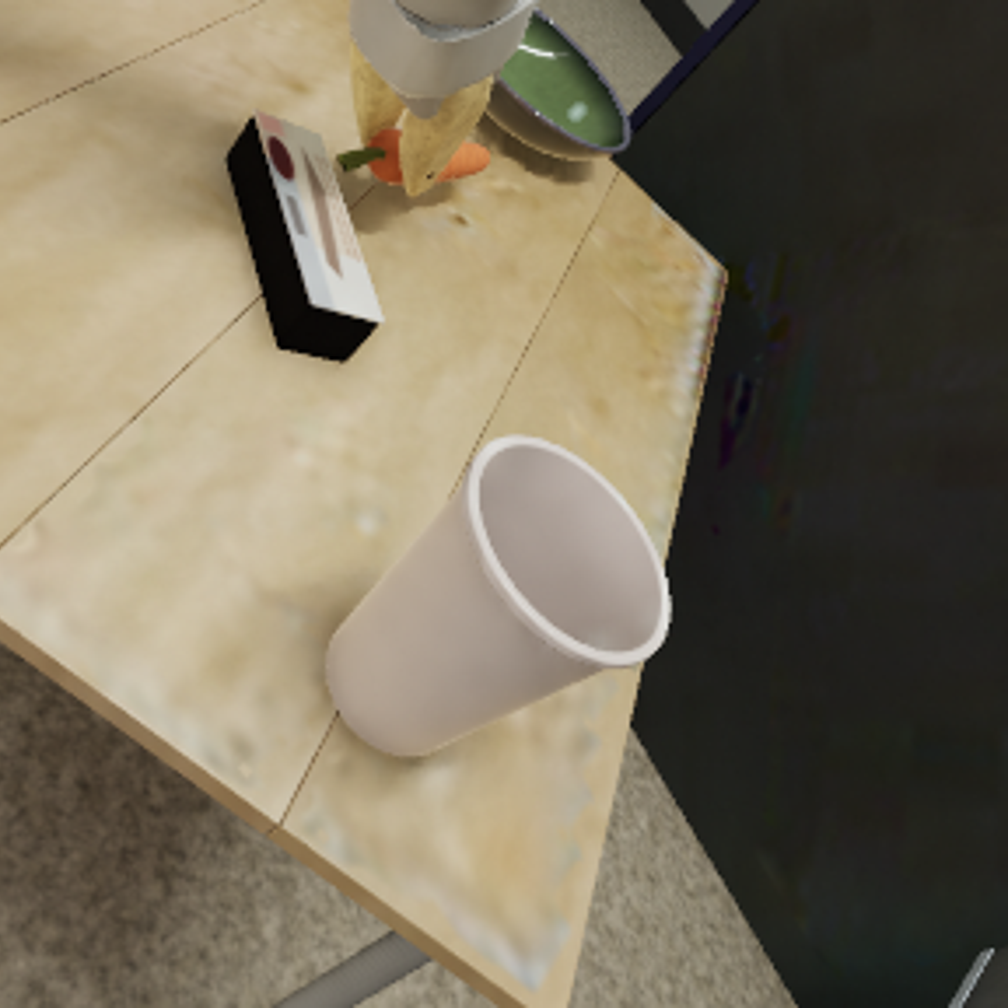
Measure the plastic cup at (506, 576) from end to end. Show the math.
True size ≈ 14.9 cm
Edges: (325, 654), (640, 520)
Size in the image = √((640 − 325)² + (654 − 520)²) = 342 px
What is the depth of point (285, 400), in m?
0.556
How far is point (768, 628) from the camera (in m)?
1.175
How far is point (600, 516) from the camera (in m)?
0.455
